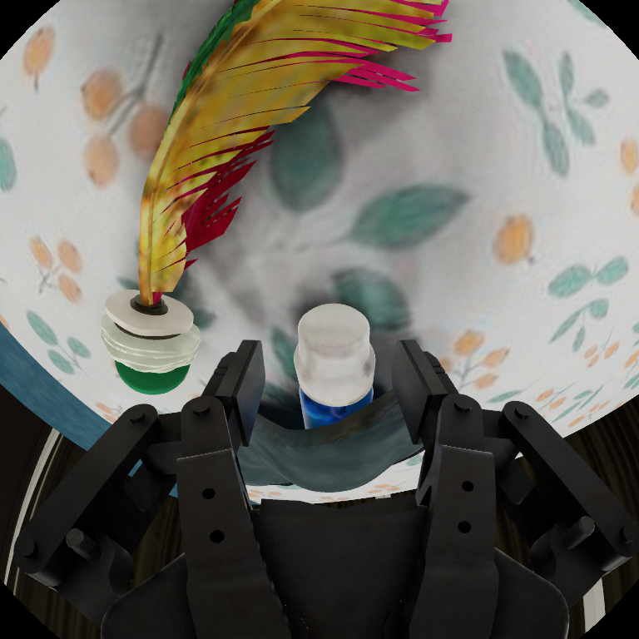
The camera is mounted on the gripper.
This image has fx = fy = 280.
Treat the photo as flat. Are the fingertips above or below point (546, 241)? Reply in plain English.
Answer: In the photo, the fingertips are below point (546, 241).
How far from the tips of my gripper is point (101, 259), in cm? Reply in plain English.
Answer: Point (101, 259) is 12 cm away.
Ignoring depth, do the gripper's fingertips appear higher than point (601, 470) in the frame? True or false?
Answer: True.
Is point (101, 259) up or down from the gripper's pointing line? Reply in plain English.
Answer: Move the gripper up.
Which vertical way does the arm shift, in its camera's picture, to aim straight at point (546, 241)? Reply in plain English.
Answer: Go up.
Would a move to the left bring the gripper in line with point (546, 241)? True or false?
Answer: false
